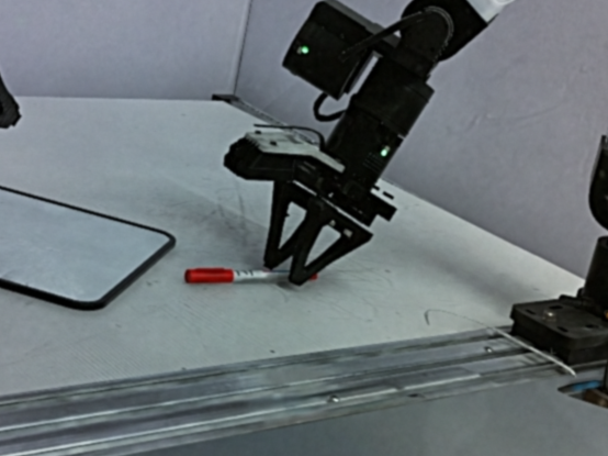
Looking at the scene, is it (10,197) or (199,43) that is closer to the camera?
(10,197)

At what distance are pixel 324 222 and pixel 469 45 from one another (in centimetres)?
49.1

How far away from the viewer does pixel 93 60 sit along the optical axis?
5.422 ft

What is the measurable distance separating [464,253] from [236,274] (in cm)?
31.9

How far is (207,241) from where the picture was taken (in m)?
1.192

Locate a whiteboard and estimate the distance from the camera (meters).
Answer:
(107,248), 1.102 meters

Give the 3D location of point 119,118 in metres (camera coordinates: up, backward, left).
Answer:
(0.132, -1.552, 0.223)

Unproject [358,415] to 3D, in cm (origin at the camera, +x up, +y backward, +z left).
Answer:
(-12.8, -87.6, -3.7)

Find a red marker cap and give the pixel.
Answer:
[206,276]

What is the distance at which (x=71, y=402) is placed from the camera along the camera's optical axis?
805 mm

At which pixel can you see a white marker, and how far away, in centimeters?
(279, 275), 112.1 centimeters

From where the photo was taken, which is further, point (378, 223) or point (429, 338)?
point (378, 223)

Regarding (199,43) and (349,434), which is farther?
(199,43)

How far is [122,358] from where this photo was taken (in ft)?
2.992

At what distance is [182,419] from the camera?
814 millimetres

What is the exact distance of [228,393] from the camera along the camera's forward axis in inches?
34.04

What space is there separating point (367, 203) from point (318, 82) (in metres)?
0.112

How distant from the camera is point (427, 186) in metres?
1.551

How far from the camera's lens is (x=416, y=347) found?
1.027 m

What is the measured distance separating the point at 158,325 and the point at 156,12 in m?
0.794
